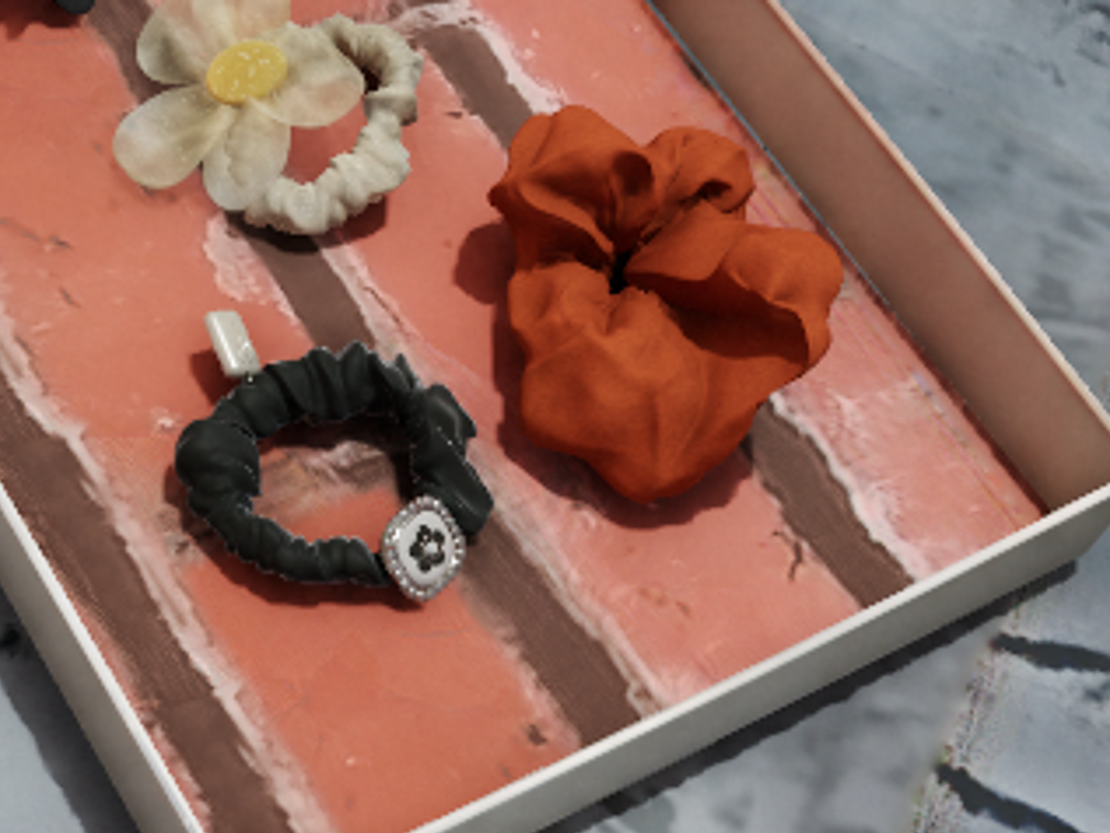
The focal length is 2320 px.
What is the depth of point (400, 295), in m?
0.557
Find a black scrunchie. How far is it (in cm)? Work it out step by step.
Position in the image: (432, 561)
Edge pixels: (182, 428), (493, 499)
Apparent size = sqrt((493 - 182)**2 + (499 - 428)**2) = 319 px
Real size ~ 7.3 cm
Distance from the camera = focal length * real size / apparent size = 2320 * 7.3 / 319 = 53.1 cm
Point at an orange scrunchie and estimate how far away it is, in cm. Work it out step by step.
Position in the image: (660, 376)
Edge pixels: (507, 169), (757, 409)
Apparent size = sqrt((757 - 507)**2 + (409 - 169)**2) = 347 px
Real size ~ 8.1 cm
Distance from the camera = focal length * real size / apparent size = 2320 * 8.1 / 347 = 54.2 cm
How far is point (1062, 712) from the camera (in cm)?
53.4
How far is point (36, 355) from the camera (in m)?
0.529
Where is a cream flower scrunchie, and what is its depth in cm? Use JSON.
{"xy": [218, 124], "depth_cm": 56.0}
